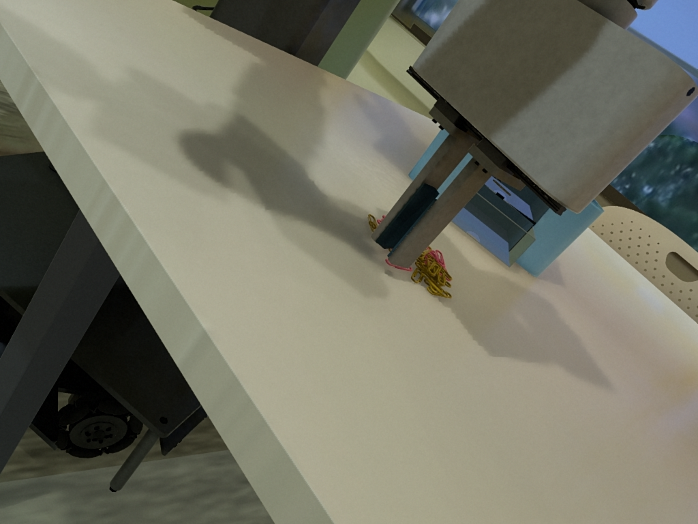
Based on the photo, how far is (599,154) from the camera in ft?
1.041

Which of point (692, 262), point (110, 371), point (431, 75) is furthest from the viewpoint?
point (692, 262)

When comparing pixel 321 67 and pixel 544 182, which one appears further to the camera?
pixel 321 67

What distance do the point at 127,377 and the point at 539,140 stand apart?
2.303 ft

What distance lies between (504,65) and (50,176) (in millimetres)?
982

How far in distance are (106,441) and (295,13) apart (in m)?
0.751

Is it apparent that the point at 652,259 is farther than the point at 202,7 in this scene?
Yes

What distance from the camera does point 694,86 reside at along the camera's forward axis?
12.03 inches

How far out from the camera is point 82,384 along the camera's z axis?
987 mm

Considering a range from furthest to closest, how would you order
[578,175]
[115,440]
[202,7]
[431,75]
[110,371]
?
[115,440], [202,7], [110,371], [431,75], [578,175]

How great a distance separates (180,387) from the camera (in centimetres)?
89.5

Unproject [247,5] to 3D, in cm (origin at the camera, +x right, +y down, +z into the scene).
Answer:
(-14.3, -36.2, 84.6)

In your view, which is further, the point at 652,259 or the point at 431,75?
the point at 652,259

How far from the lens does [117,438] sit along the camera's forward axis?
3.351ft

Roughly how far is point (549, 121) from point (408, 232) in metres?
0.117

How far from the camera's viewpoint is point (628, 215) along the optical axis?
137.6cm

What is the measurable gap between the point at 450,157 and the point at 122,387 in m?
0.623

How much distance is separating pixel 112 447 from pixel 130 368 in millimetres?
255

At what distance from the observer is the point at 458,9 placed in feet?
1.279

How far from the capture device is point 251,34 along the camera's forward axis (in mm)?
855

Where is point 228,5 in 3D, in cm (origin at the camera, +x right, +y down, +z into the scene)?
(-17.3, -36.6, 85.5)

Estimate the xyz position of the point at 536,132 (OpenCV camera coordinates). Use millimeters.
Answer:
(105, -73, 337)

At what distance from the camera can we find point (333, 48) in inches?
86.84
